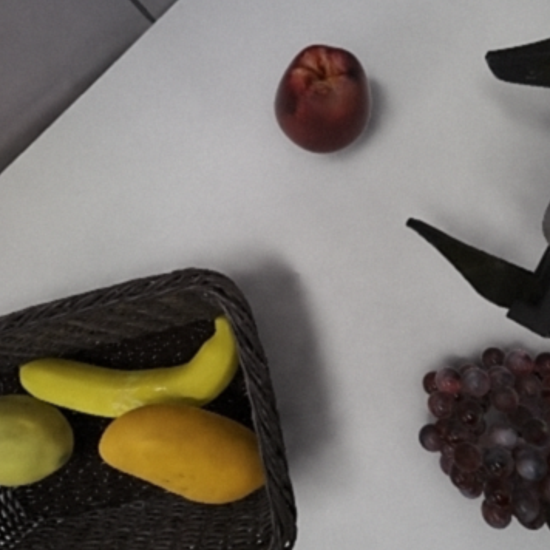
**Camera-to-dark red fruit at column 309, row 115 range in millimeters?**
283 mm.

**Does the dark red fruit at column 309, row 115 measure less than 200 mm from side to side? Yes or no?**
Yes.

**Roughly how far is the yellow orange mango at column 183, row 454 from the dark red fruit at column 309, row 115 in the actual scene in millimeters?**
239 mm.

